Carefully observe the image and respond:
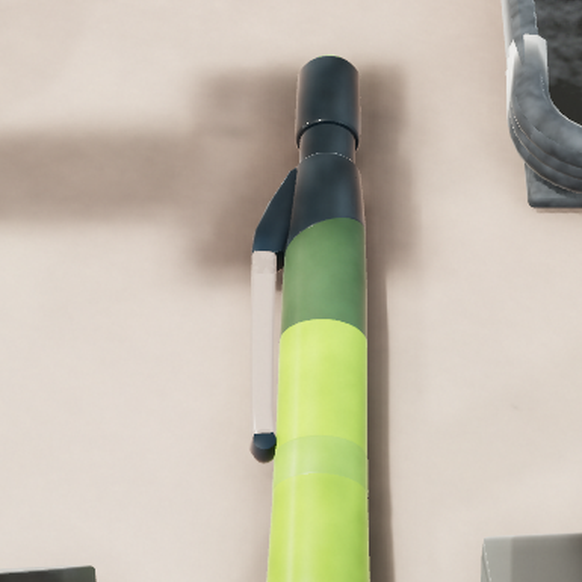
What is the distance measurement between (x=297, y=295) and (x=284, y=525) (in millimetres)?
32

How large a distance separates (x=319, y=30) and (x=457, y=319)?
2.50 inches

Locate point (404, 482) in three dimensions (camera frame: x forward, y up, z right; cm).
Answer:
(14.4, -2.4, 1.4)

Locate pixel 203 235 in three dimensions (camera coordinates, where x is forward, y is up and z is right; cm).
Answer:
(17.0, 0.8, -1.3)

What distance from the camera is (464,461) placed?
0.145 meters

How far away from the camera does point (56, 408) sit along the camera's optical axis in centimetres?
15.3

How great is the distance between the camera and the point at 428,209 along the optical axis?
17.0 cm

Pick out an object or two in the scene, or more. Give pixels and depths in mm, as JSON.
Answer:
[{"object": "green mechanical pencil", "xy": [330, 297], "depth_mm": 148}]

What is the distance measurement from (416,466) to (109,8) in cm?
10.3

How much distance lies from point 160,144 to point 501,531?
0.081m

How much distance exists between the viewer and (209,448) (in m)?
0.149

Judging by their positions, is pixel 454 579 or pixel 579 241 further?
pixel 579 241

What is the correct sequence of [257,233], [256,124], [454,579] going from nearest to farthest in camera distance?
[454,579] → [257,233] → [256,124]

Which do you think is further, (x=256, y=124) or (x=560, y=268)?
(x=256, y=124)

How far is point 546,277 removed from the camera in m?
0.161

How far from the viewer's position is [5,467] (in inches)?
5.85

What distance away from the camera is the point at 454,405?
15.0cm

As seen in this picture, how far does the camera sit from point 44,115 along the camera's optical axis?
0.613ft
